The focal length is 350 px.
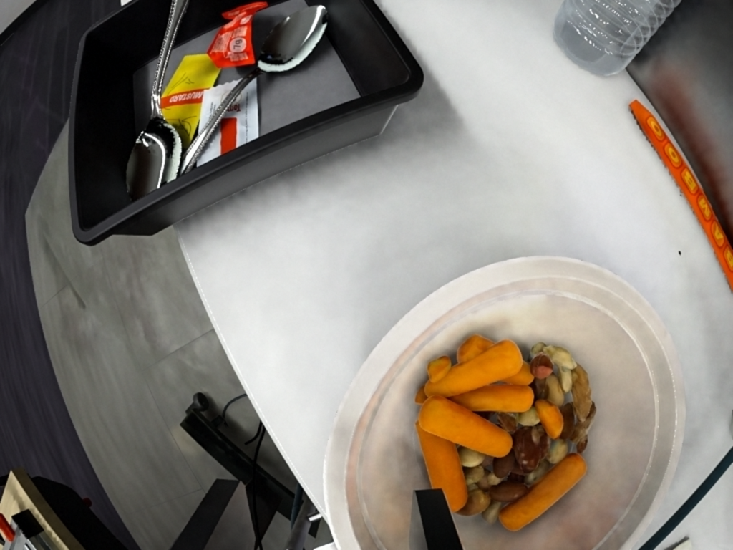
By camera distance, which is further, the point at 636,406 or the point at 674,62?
the point at 674,62

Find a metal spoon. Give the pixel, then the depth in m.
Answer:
(144, 159), 0.167 m

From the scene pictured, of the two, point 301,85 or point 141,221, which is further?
point 301,85

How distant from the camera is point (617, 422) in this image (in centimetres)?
12.9

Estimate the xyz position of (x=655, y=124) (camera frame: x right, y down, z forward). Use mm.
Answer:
(210, -109, 175)

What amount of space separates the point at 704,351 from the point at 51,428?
1.842 metres

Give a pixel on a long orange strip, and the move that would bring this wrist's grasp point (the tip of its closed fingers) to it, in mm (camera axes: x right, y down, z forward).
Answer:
(701, 205), offset (251, -105, 102)

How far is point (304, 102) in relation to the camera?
179mm

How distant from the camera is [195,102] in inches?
6.94

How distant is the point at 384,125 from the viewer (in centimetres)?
16.4

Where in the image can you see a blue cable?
(656, 537)

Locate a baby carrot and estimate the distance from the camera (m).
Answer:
(456, 419), 0.130 m

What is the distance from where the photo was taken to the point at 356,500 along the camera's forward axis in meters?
0.104

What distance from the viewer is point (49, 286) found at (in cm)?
103.1

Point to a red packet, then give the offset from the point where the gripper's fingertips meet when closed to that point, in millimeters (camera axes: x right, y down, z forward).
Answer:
(222,54), offset (-77, -185, 100)

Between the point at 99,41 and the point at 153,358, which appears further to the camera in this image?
the point at 153,358

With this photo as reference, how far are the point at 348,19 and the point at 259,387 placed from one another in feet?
0.649

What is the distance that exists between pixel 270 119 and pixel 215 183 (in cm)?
5.8

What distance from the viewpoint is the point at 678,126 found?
0.170 meters

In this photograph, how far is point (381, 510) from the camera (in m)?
0.118

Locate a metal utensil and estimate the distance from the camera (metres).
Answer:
(304, 26), 0.179 metres

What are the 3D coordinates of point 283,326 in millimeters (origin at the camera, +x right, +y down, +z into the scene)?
(-39, 25, 162)

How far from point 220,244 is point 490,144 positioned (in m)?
0.156
